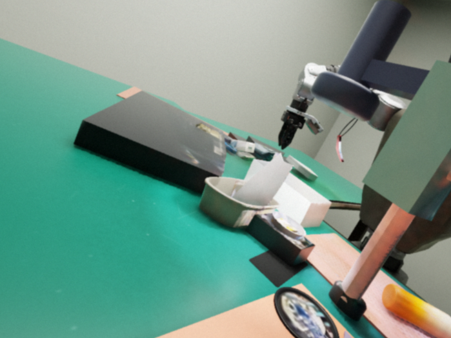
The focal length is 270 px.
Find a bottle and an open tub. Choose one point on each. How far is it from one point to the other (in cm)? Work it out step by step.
Bottle: at (450, 329), depth ≈ 36.1 cm
Open tub: at (226, 211), depth ≈ 37.7 cm
Difference across the image ≈ 33.3 cm
Depth difference = 37.7 − 36.1 = 1.6 cm
Straight-line distance = √(difference across the image² + depth difference²) = √(33.3² + 1.6²) = 33.3 cm
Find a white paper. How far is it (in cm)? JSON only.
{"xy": [259, 193], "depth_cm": 43.0}
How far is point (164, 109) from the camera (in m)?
0.687
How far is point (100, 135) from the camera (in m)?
0.388
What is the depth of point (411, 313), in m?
0.362
